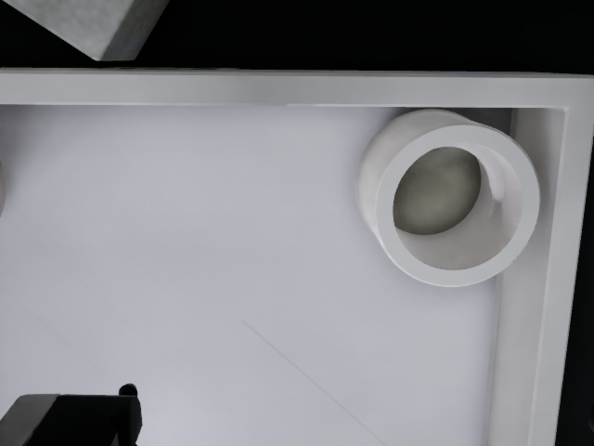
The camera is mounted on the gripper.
Depth reading at point (x=539, y=305)?
(A) 4.5 centimeters
(B) 12.9 centimeters
(C) 2.7 centimeters
(D) 7.7 centimeters
Answer: (B)
Please tell me the depth of point (x=14, y=379) as seen from the camera.
(A) 7.9 centimeters
(B) 30.1 centimeters
(C) 15.4 centimeters
Answer: (C)
Need depth of point (x=237, y=251) from the camera.
(A) 8.5 centimeters
(B) 44.7 centimeters
(C) 14.8 centimeters
(D) 25.7 centimeters
Answer: (C)
Can you tell how far point (x=345, y=394) is from the camera?
(A) 1.5 centimeters
(B) 7.3 centimeters
(C) 3.3 centimeters
(D) 15.8 centimeters
Answer: (D)
